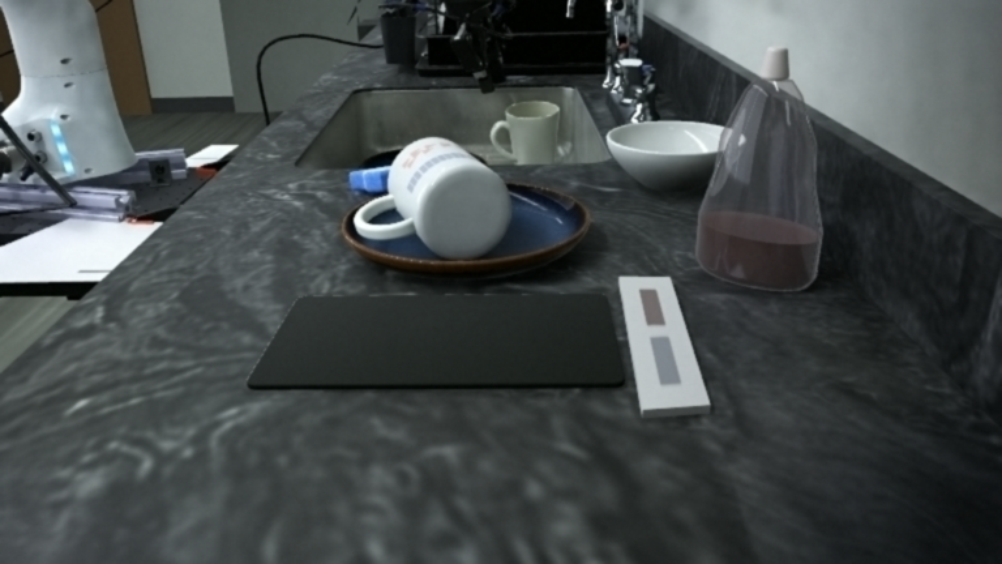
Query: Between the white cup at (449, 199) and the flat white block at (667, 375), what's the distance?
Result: about 24.1 centimetres
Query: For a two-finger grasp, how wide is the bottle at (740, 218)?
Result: about 7.7 centimetres
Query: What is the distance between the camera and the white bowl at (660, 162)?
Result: about 82.4 centimetres
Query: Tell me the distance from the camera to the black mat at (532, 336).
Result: about 57.0 centimetres
